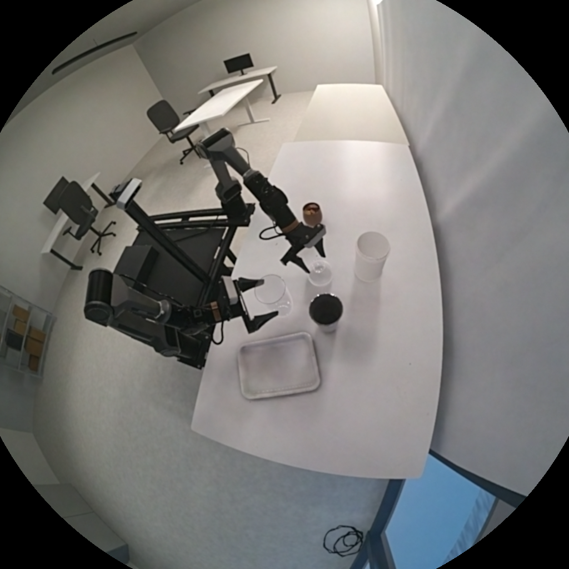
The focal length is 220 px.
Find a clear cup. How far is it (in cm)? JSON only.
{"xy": [275, 285], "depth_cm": 65.3}
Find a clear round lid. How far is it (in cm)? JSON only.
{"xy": [323, 278], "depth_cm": 68.1}
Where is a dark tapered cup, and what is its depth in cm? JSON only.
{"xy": [321, 312], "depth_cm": 59.1}
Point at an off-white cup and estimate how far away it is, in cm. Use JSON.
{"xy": [375, 255], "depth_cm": 69.2}
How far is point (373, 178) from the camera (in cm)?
88.2
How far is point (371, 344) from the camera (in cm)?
60.1
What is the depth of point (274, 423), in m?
0.56
